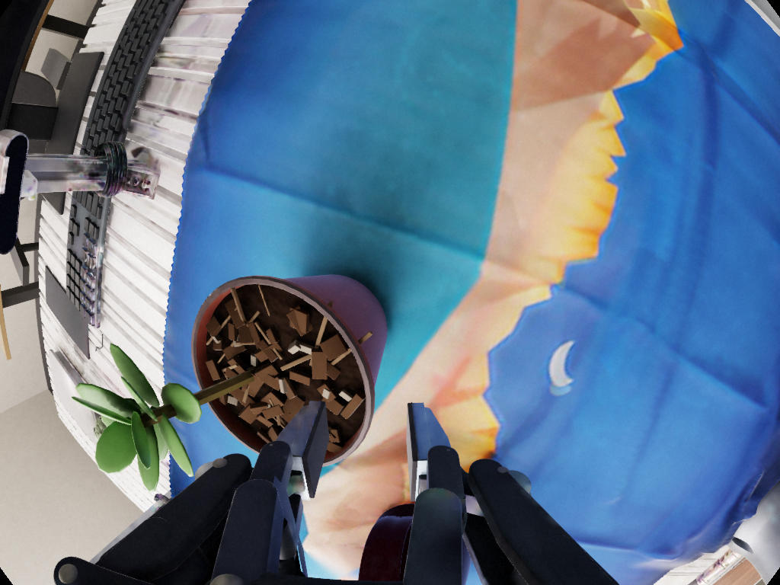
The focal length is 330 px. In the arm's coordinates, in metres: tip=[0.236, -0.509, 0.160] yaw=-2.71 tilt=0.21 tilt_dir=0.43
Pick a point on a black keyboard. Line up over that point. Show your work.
Black keyboard: at (119, 96)
Spot straight below the gripper: (409, 329)
Error right in the picture ≈ -0.331 m
Error up in the picture ≈ 0.250 m
Picture right, in the arm's axes = (cos(yaw), sin(yaw)) = (cos(-2.71), sin(-2.71)) = (-0.908, -0.418)
Picture up, in the arm's axes = (-sin(yaw), cos(yaw)) = (0.418, -0.908)
Move = error right × picture right + error up × picture up = -0.331 × (-0.908, -0.418) + 0.250 × (0.418, -0.908) = (0.405, -0.089) m
Target = tip + move = (0.236, -0.509) + (0.405, -0.089) = (0.641, -0.598) m
Distance to move = √(0.405² + (-0.089)²) = 0.415 m
Lined up already (within 0.02 m)? 0.415 ≥ 0.02, so no
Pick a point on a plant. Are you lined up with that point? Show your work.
Plant: at (329, 359)
Spot straight below the gripper: (409, 329)
Error right in the picture ≈ -0.022 m
Error up in the picture ≈ 0.016 m, ignoring height (the point only appears below the landing spot because of the viewpoint)
Picture right, in the arm's axes = (cos(yaw), sin(yaw)) = (cos(-2.71), sin(-2.71)) = (-0.908, -0.418)
Picture up, in the arm's axes = (-sin(yaw), cos(yaw)) = (0.418, -0.908)
Move = error right × picture right + error up × picture up = -0.022 × (-0.908, -0.418) + 0.016 × (0.418, -0.908) = (0.027, -0.005) m
Target = tip + move = (0.236, -0.509) + (0.027, -0.005) = (0.263, -0.514) m
Distance to move = √(0.027² + (-0.005)²) = 0.027 m
Lined up (within 0.02 m)? 0.027 ≥ 0.02, so no
